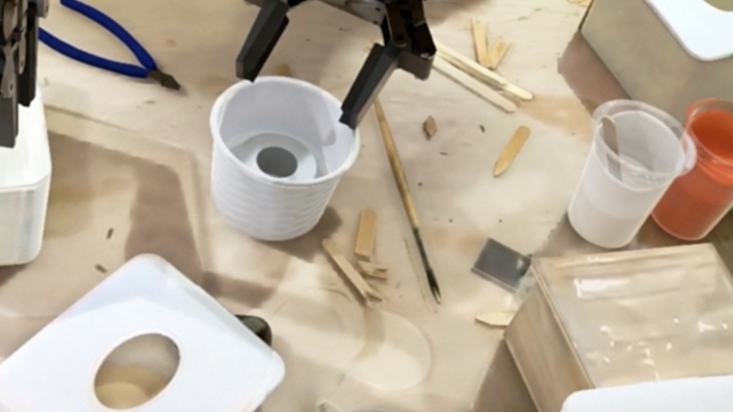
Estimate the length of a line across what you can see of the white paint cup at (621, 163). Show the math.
Physical span ≈ 10.2 cm
Opposite edges: (571, 223), (666, 113)
Span in the image = sqrt((666 - 571)^2 + (223 - 113)^2) = 145 px
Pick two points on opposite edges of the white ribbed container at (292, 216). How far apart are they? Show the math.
Physical span ≈ 10.8 cm
Opposite edges: (285, 76), (285, 240)
Span in the image = 240 - 76 = 164 px
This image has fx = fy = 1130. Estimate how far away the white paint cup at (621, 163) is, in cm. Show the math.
Depth = focal length * physical span / span in the image = 1130 * 10.2 / 145 = 79.5 cm
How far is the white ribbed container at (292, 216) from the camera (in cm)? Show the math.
Depth = focal length * physical span / span in the image = 1130 * 10.8 / 164 = 74.4 cm
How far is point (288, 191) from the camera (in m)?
0.69
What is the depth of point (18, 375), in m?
0.61
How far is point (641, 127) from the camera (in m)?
0.79
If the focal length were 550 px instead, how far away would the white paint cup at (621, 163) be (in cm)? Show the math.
Depth = focal length * physical span / span in the image = 550 * 10.2 / 145 = 38.7 cm
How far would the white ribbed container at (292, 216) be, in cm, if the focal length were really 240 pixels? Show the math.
Depth = focal length * physical span / span in the image = 240 * 10.8 / 164 = 15.8 cm
